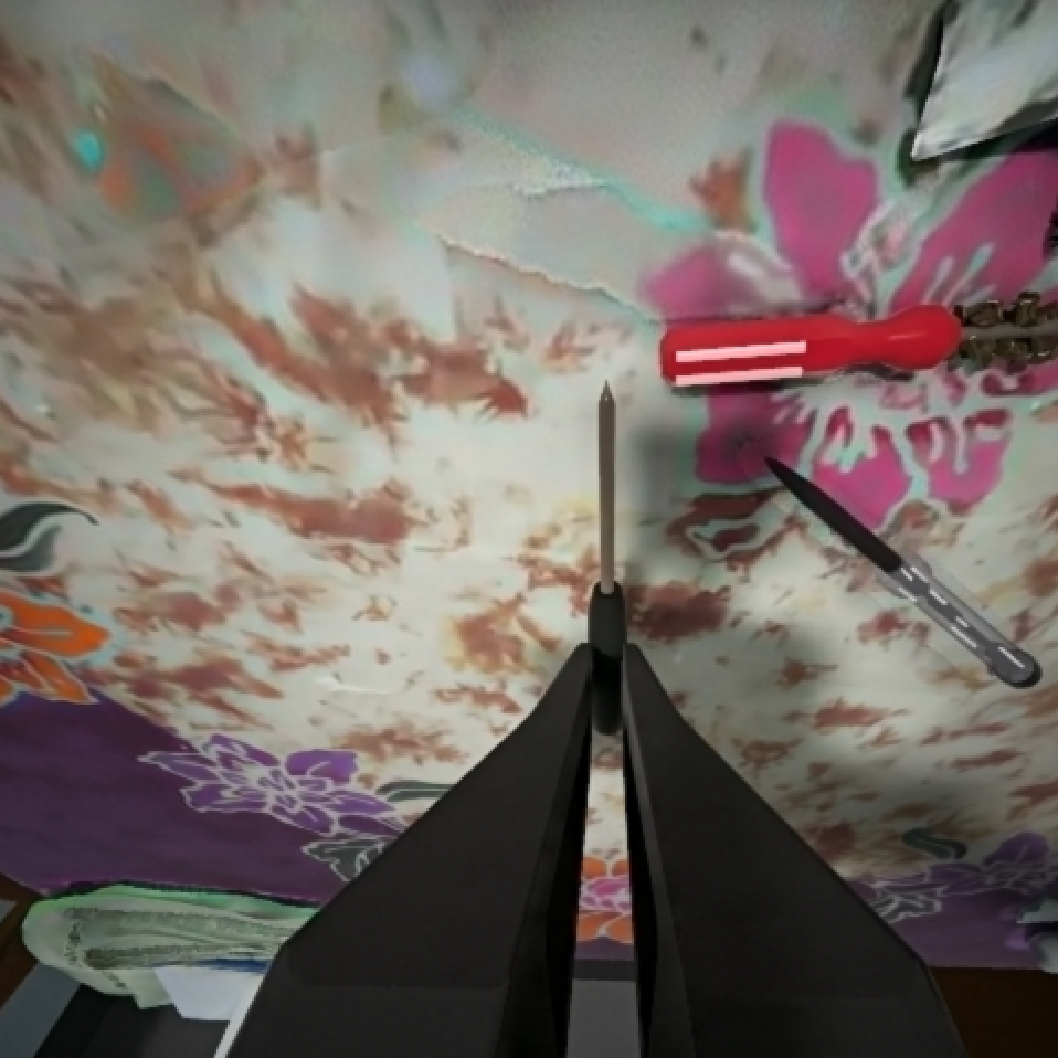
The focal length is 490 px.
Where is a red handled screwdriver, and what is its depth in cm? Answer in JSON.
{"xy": [743, 358], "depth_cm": 10.2}
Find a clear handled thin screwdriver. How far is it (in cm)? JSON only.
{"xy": [979, 632], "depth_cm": 15.1}
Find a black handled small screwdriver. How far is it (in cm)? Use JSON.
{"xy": [615, 623], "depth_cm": 10.2}
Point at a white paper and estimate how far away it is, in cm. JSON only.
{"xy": [206, 995], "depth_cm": 35.8}
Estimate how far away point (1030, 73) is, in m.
0.079
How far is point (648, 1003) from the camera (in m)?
0.073
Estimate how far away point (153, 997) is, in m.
0.390
